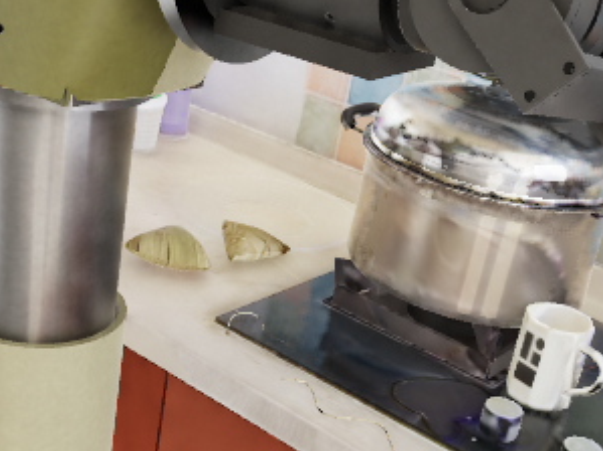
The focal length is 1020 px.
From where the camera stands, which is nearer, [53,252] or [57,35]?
[57,35]

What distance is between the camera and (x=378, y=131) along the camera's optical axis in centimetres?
119.9

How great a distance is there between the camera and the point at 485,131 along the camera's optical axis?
43.53 inches

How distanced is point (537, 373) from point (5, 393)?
582mm

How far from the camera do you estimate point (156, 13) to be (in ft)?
2.22

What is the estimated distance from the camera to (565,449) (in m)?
1.02

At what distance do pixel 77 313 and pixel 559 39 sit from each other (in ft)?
1.61

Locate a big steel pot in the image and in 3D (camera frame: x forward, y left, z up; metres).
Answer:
(390, 232), at (1.177, -0.101, -0.008)

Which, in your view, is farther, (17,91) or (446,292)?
(446,292)

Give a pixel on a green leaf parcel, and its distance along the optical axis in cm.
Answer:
(253, 242), 137.3 cm

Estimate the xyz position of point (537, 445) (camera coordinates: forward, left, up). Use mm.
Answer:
(1069, -246, -231)

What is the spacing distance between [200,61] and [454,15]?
0.995 ft

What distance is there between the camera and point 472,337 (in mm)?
1268

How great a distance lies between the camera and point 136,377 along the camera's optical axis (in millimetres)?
1252

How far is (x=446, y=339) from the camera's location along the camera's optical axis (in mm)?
1194

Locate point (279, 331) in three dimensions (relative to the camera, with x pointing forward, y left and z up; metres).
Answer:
(1.205, 0.027, -0.126)

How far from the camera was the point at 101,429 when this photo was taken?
887 mm

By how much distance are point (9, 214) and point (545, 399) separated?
2.096ft
